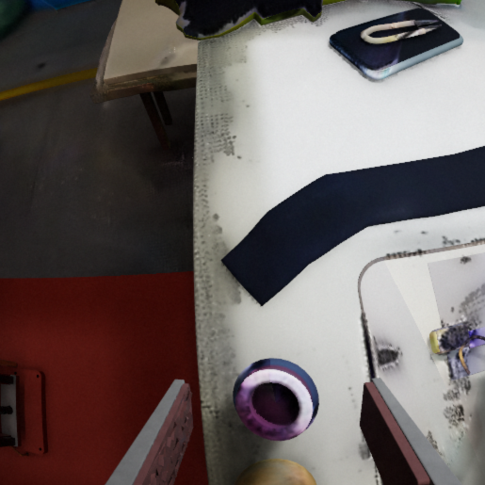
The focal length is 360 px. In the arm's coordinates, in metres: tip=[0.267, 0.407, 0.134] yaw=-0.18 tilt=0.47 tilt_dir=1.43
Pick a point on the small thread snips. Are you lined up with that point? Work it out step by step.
Small thread snips: pixel (393, 38)
Going straight down, the gripper lands at: (277, 395)
Offset right in the image ~ 0.116 m
Offset up in the image ~ 0.302 m
Image right, in the arm's axes = (cos(yaw), sin(yaw)) = (cos(-0.18), sin(-0.18)) = (0.984, -0.179)
Image up, in the arm's axes = (-sin(yaw), cos(yaw)) = (0.179, 0.984)
Move = offset right * image right + offset up * image up = 0.116 * (0.984, -0.179) + 0.302 * (0.179, 0.984) = (0.168, 0.276) m
Goal = tip + move = (0.267, 0.407) + (0.168, 0.276) = (0.435, 0.683) m
Distance to move = sqrt(0.168**2 + 0.276**2) = 0.323 m
Lined up (within 0.02 m)? 0.323 >= 0.02, so no
